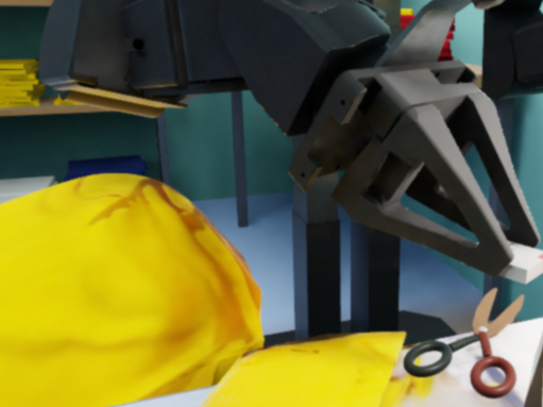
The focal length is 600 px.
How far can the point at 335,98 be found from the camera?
0.852 feet

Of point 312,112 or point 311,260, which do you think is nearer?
point 312,112

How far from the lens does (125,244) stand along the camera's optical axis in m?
0.455

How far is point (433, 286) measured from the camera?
6.550ft

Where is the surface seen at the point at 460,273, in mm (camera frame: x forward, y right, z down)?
(2065, 668, 250)

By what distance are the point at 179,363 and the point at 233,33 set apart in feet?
0.734

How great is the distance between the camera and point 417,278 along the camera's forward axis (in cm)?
206.1

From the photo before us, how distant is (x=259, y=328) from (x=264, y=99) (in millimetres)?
176

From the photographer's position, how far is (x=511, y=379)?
0.262m

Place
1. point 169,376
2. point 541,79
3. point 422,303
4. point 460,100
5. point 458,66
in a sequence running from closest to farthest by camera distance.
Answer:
point 460,100 < point 458,66 < point 169,376 < point 541,79 < point 422,303

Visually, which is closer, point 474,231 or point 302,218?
point 474,231

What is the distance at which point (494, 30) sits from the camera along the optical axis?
0.762m

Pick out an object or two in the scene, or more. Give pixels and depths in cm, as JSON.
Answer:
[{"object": "scissors", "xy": [495, 392], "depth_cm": 25.6}]

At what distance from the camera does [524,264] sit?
0.254 meters

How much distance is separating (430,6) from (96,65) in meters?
0.302

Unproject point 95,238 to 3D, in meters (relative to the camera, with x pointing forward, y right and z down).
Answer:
(0.462, -0.124, 0.025)

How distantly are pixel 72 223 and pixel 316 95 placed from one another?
25.7 centimetres

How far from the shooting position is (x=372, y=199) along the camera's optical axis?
0.927 ft
